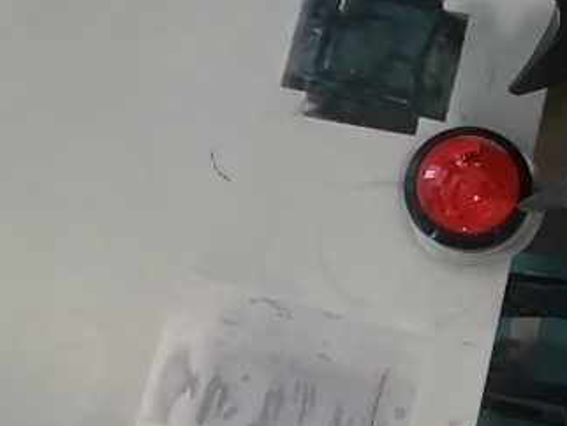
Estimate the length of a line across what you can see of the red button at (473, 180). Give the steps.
Physical span ~ 11.4 cm
Endpoints: (473, 127), (473, 267)
Span in pixels = 267 - 127 = 140 px
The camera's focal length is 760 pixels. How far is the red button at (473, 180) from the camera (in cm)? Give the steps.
Depth = focal length * physical span / span in pixels = 760 * 11.4 / 140 = 61.9 cm
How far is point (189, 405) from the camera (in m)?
0.640
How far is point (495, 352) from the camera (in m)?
1.287
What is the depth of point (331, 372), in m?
0.628
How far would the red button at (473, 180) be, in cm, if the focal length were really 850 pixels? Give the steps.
Depth = focal length * physical span / span in pixels = 850 * 11.4 / 140 = 69.2 cm
